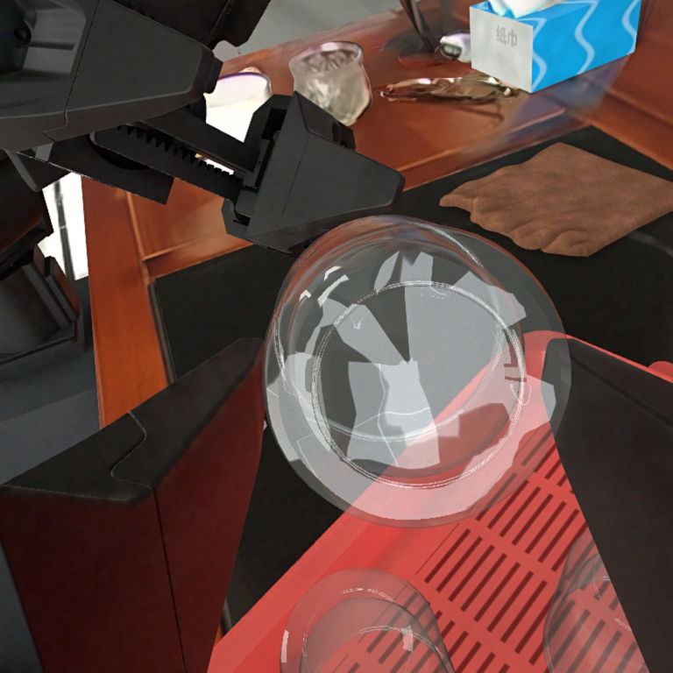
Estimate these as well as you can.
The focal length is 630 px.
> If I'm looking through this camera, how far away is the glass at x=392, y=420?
It's 9.5 centimetres away.
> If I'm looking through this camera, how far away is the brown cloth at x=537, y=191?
It's 48.3 centimetres away.
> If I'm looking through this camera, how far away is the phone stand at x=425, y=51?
It's 72.4 centimetres away.
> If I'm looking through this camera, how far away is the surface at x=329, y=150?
It's 22.1 centimetres away.
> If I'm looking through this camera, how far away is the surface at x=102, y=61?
It's 14.6 centimetres away.
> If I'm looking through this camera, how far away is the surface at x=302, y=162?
It's 23.1 centimetres away.
